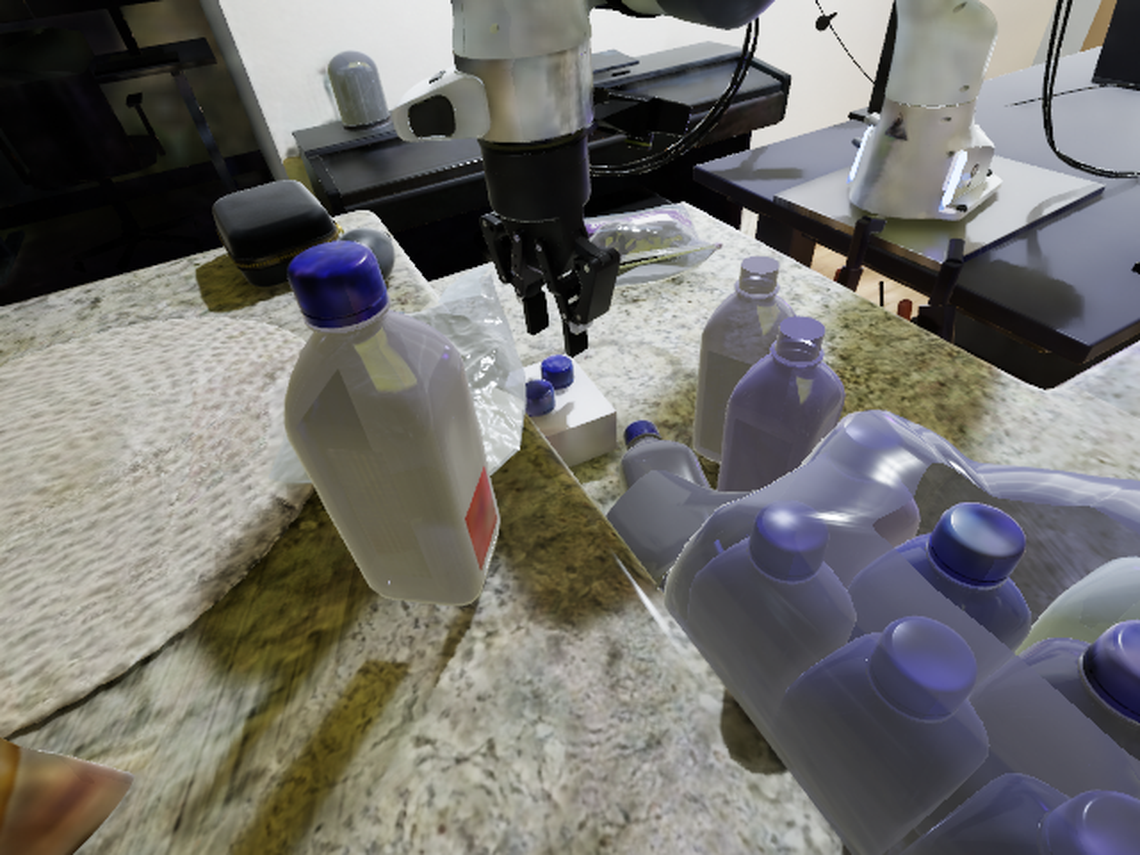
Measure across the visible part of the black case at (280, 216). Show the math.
True size ≈ 10.1 cm
Edge pixels: (231, 258), (309, 193)
Size in pixels = √((309 − 231)² + (258 − 193)²) = 102 px
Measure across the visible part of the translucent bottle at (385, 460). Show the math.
True size ≈ 7.7 cm
Edge pixels: (310, 479), (482, 436)
Size in pixels = √((482 − 310)² + (479 − 436)²) = 177 px
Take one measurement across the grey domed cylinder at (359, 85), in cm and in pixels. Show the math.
True size ≈ 12.4 cm
Edge pixels: (333, 93), (381, 80)
Size in pixels = √((381 − 333)² + (93 − 80)²) = 50 px
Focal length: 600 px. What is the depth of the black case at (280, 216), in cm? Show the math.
Depth = focal length × true size ÷ size in pixels = 600 × 10.1 ÷ 102 = 59.4 cm
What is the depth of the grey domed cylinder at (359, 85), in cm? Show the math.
Depth = focal length × true size ÷ size in pixels = 600 × 12.4 ÷ 50 = 148.8 cm
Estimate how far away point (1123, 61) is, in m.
1.22
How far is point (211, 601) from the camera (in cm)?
31.7
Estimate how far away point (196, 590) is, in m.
0.32
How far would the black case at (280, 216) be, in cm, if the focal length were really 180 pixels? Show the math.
Depth = focal length × true size ÷ size in pixels = 180 × 10.1 ÷ 102 = 17.8 cm
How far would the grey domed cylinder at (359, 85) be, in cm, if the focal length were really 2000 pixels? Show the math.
Depth = focal length × true size ÷ size in pixels = 2000 × 12.4 ÷ 50 = 496.0 cm
